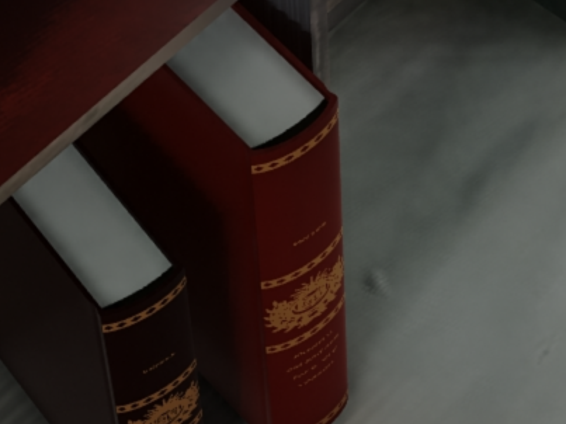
How far does the surface at column 33, row 237 lie from the point of view of this shot (feet)? Tell me briefly. The surface at column 33, row 237 sits about 4.3 ft away.
depth of the surface at column 231, row 170
(Unit: feet) Tell me briefly. It's roughly 4.2 ft from the lens.
Estimate depth: the surface at column 209, row 232. (Unit: feet) Tell me briefly. It's roughly 4.5 ft from the lens.
Can you measure the surface at column 33, row 237 to the surface at column 231, row 170 (feet)? Tell me briefly. Best guess: 0.3 ft.
Determine the distance from the surface at column 277, row 361 to the surface at column 249, row 362. (Unit: feet) Tell me briefly. It comes to 0.1 ft.
Compute the depth of the surface at column 231, row 405 in camera coordinates. (Unit: feet) Tell me briefly. Roughly 4.9 ft from the viewpoint.
In this picture, how far from the camera is the surface at column 226, row 292 (feet)? Tell me briefly. Somewhere near 4.6 ft.
What is the direct line distance between the surface at column 226, row 292 and the surface at column 231, row 405 (feet)? Tell me briefly. The distance is about 0.4 ft.
